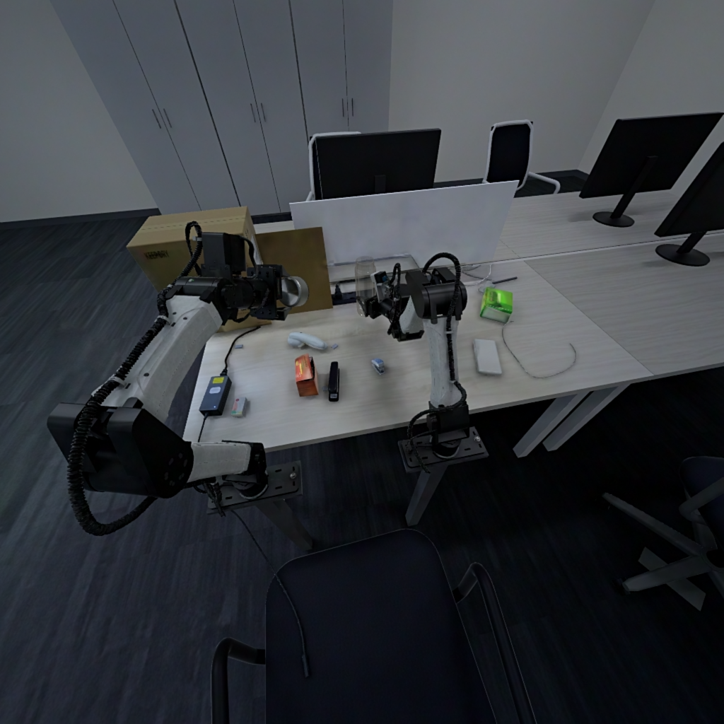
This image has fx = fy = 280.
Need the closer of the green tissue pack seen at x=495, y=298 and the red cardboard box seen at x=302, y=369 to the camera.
red cardboard box

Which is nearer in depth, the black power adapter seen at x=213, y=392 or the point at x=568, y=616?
black power adapter seen at x=213, y=392

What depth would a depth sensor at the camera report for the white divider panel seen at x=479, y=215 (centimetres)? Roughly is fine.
102

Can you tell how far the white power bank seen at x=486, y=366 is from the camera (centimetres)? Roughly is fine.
89

